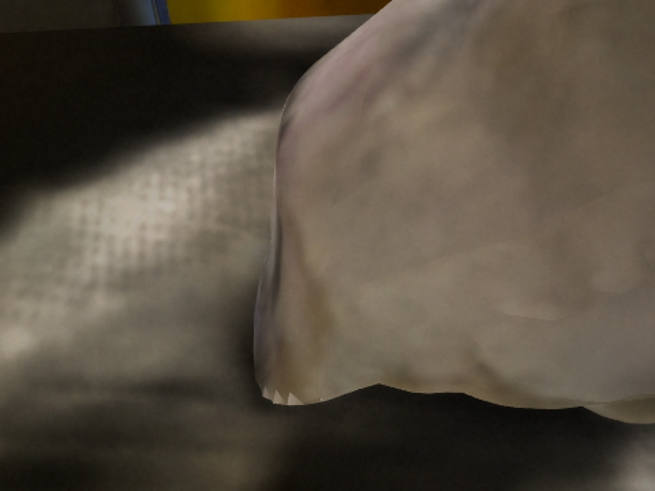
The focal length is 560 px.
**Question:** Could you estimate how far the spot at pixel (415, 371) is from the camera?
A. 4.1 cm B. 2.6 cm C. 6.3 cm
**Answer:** C

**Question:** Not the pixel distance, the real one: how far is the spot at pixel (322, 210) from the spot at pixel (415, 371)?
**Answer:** 2.1 cm

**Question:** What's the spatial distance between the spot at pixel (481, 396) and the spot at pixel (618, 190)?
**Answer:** 3.0 cm

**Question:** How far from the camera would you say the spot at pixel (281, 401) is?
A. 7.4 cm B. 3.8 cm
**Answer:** A

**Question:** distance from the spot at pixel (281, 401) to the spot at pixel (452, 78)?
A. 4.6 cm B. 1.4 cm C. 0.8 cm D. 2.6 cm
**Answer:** A

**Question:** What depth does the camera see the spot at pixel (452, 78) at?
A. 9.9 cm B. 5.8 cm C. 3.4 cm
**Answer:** B

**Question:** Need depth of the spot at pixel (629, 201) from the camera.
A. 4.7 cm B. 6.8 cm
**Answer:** A

